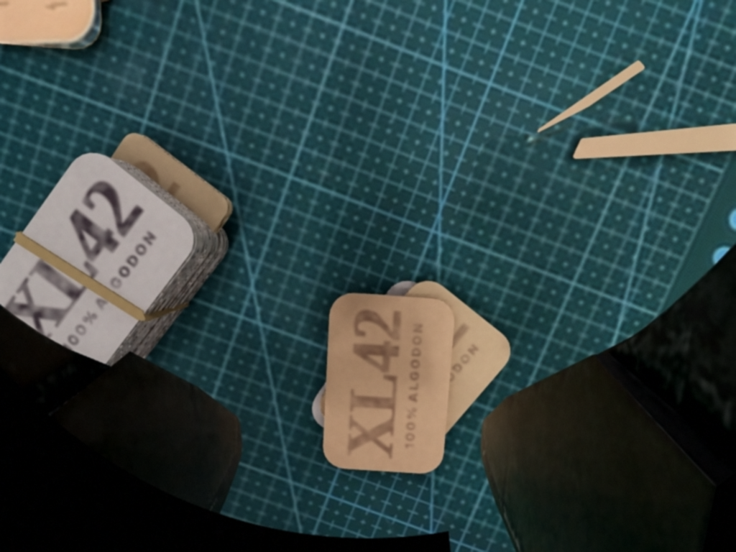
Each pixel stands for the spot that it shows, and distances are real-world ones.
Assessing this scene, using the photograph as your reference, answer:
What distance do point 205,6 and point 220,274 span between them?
8.4 cm

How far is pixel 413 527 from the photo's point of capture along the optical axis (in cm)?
15.1

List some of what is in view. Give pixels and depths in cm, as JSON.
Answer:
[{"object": "loose offcut", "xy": [711, 143], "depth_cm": 13.3}]

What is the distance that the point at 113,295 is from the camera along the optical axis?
11.7 centimetres

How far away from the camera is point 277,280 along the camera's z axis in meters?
0.142

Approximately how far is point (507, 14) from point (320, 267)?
0.098m

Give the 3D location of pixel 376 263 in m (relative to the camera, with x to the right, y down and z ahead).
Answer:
(0.003, -0.004, 0.141)

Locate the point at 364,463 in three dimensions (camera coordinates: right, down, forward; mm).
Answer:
(-1, 62, 141)

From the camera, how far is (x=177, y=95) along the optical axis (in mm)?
136

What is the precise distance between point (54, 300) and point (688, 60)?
0.662 feet

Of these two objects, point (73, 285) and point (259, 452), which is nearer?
point (73, 285)

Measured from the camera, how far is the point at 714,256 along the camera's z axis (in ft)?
0.456

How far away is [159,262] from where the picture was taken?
0.381ft

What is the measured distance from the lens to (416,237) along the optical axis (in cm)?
14.0

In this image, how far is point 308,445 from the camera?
0.486 feet

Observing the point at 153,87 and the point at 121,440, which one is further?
the point at 153,87

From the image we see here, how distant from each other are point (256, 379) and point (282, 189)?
0.213 ft
